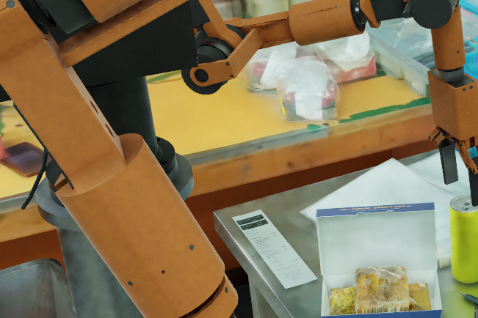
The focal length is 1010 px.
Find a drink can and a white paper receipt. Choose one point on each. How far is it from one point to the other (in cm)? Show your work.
Drink can: at (473, 233), depth ~ 150.9 cm
White paper receipt: at (268, 236), depth ~ 172.4 cm
Difference across the image ~ 32.4 cm
Depth difference = 172.4 - 150.9 = 21.5 cm
Distance = sqrt(difference across the image**2 + depth difference**2) = sqrt(32.4**2 + 21.5**2) = 38.9 cm
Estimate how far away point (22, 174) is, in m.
2.004
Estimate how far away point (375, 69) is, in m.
2.358
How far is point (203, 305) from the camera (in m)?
0.721
